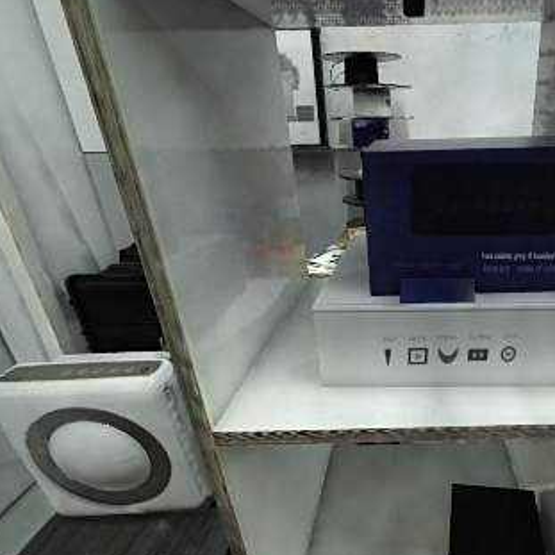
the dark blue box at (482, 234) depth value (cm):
25.9
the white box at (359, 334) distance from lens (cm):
29.8
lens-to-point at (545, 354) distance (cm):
25.0
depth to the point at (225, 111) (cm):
35.5
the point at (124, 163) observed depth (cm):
25.4
